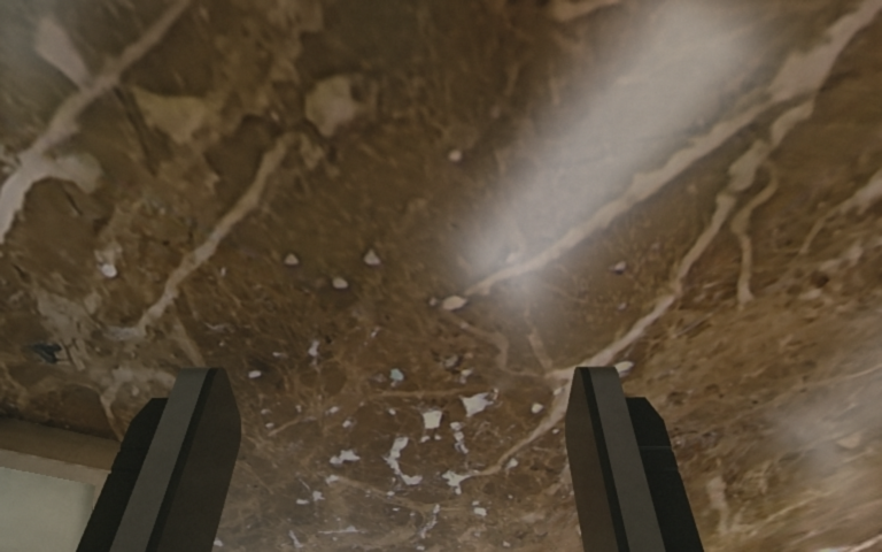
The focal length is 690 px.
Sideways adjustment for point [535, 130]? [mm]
Right: 29 mm
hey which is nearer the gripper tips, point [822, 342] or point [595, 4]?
Point [595, 4]
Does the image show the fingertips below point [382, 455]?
No
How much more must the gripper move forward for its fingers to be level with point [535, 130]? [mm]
54 mm
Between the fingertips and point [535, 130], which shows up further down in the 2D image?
The fingertips
